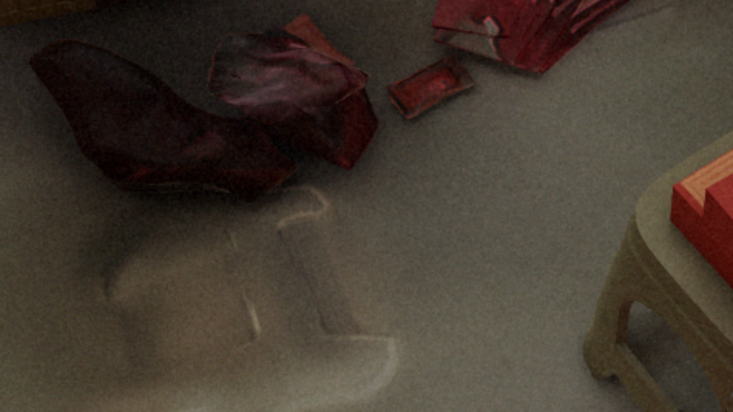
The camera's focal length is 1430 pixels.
The distance between the lens and the red packet near <440, 87> is 1.73 m.
As far as I can tell, the crumpled packaging near <284, 71> is 1.63 m from the camera.
As far as I can tell, the spot at pixel <23, 20> is 1.89 m from the camera.
Comparing the spot at pixel <281, 30> with the spot at pixel <672, 239>, the nearer to the camera is the spot at pixel <672, 239>.
